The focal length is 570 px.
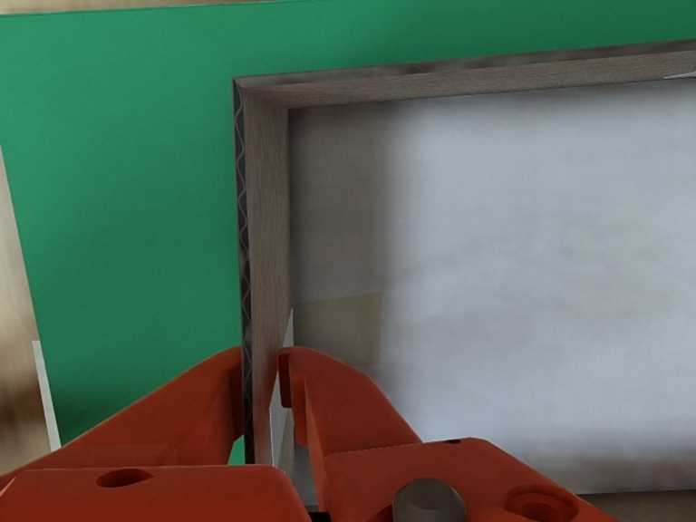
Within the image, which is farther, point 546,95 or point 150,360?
point 150,360

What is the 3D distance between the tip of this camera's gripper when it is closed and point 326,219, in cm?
3.5

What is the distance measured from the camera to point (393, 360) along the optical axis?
0.493ft

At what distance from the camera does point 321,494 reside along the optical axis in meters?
0.081

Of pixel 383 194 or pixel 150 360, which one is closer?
pixel 383 194

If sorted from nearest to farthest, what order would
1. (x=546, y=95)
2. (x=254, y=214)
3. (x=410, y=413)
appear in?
1. (x=254, y=214)
2. (x=546, y=95)
3. (x=410, y=413)

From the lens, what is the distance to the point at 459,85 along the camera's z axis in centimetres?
10.9

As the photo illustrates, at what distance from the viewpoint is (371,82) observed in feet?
0.299

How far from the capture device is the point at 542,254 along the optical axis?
14.3 cm

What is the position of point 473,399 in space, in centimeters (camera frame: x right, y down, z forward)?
(3.3, 3.7, 15.3)

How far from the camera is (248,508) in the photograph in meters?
0.042

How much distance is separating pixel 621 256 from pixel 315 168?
0.259 ft

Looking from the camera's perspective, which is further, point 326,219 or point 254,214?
point 326,219

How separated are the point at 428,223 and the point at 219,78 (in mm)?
64

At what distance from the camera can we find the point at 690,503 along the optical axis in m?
0.155

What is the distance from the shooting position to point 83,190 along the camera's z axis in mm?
152

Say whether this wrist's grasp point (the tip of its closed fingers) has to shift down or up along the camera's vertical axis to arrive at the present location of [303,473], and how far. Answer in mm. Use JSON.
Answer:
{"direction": "down", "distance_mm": 39}

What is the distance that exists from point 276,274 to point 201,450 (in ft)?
0.148

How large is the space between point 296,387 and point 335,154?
0.060m

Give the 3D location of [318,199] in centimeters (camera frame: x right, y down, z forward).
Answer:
(-0.7, -1.5, 14.0)

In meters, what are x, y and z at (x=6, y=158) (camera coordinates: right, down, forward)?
(-0.089, -0.027, 0.149)

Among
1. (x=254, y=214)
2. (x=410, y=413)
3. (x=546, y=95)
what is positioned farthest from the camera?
(x=410, y=413)

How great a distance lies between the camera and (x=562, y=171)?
0.138 metres

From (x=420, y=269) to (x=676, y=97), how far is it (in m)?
0.072

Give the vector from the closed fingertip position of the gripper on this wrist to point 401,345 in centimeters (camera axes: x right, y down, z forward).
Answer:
(1.8, 0.2, 2.7)

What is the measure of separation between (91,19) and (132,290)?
70mm

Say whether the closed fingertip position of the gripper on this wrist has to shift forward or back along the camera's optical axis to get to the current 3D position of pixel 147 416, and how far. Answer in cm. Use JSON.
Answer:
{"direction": "back", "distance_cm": 3.9}
